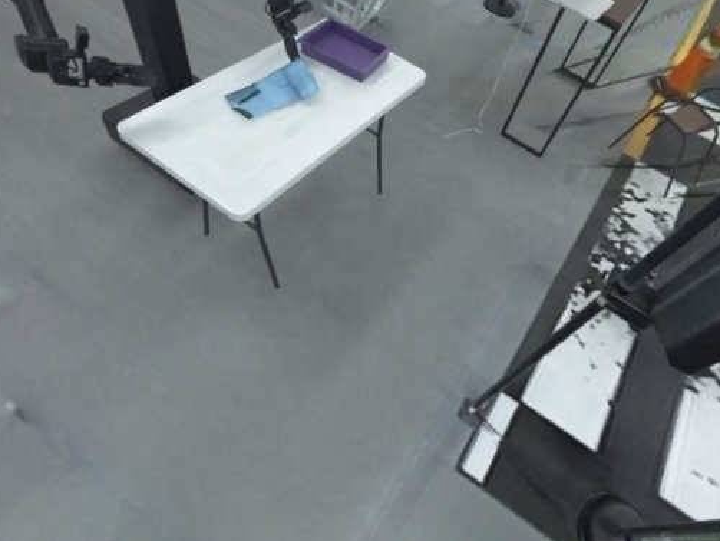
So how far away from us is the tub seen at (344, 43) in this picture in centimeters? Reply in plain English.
Somewhere near 206 cm.

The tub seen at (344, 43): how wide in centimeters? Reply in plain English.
It measures about 34 cm.

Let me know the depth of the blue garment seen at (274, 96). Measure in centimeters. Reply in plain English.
Around 175 cm.

